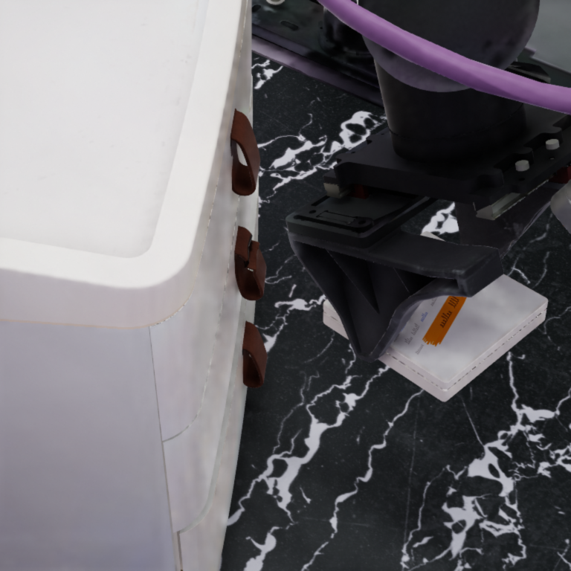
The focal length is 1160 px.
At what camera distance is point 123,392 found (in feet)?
1.517

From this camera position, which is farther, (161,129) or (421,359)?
(421,359)

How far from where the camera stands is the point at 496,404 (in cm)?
69.7

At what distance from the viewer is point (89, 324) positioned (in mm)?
432

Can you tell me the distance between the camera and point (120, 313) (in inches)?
16.77

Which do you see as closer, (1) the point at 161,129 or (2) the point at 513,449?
(1) the point at 161,129

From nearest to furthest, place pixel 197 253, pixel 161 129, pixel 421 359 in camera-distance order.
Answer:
pixel 197 253 → pixel 161 129 → pixel 421 359

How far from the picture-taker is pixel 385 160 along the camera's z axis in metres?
0.487

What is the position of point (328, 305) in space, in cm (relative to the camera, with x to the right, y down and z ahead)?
(2.1, 0.9, 55.8)

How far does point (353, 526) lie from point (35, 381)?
244 millimetres

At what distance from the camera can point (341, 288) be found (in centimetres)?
53.1

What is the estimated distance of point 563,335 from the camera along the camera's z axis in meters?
0.733

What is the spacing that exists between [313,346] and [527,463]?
0.488 feet

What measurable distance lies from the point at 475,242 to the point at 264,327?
19.5 cm

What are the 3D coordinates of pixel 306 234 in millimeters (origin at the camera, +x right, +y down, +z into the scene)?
(9, -22, 493)

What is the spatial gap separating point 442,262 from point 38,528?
23.8cm

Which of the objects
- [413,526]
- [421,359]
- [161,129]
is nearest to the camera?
[161,129]

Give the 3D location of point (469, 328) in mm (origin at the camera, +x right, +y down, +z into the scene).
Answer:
(86, 20, 544)

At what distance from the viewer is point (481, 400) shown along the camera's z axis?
69.8 centimetres

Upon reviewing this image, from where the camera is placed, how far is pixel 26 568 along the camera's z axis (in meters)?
0.579

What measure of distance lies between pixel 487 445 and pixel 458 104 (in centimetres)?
27.9

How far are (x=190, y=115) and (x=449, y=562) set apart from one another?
292 mm
